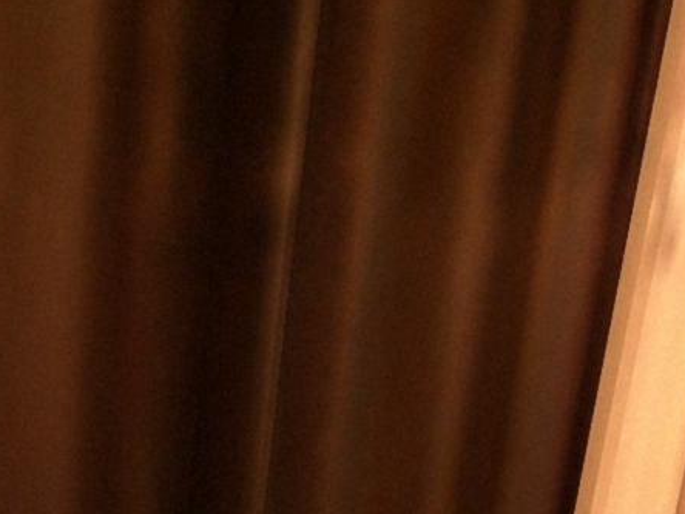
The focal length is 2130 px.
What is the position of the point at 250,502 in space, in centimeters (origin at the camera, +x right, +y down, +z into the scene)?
(-1.5, 4.1, 35.2)

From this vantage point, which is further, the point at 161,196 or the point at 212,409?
the point at 212,409

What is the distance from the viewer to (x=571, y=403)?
0.39 metres

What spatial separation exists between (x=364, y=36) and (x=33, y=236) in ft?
0.20

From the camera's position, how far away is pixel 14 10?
0.932 feet

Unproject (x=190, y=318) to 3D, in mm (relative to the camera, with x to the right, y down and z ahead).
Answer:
(-23, 9, 327)

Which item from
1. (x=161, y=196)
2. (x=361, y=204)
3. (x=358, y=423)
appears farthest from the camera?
(x=358, y=423)

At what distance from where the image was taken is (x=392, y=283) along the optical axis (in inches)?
13.87

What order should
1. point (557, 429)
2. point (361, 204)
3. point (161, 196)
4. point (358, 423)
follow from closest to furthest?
1. point (161, 196)
2. point (361, 204)
3. point (358, 423)
4. point (557, 429)

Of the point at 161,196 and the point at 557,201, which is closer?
the point at 161,196

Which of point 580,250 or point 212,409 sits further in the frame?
point 580,250

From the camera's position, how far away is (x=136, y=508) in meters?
0.34

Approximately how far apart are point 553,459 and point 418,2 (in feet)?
0.35

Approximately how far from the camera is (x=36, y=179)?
0.978 feet

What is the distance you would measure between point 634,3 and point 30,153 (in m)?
0.11

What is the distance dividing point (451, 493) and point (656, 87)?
0.08 m

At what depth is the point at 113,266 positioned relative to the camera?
0.32 meters

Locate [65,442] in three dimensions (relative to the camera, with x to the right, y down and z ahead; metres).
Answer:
(-0.042, 0.028, 0.324)

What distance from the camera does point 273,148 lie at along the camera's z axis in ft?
1.06

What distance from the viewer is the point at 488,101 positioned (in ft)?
1.13

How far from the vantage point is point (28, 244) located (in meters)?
0.30

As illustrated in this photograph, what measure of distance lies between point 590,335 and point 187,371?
3.49 inches

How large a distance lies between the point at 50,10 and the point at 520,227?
10.7 cm
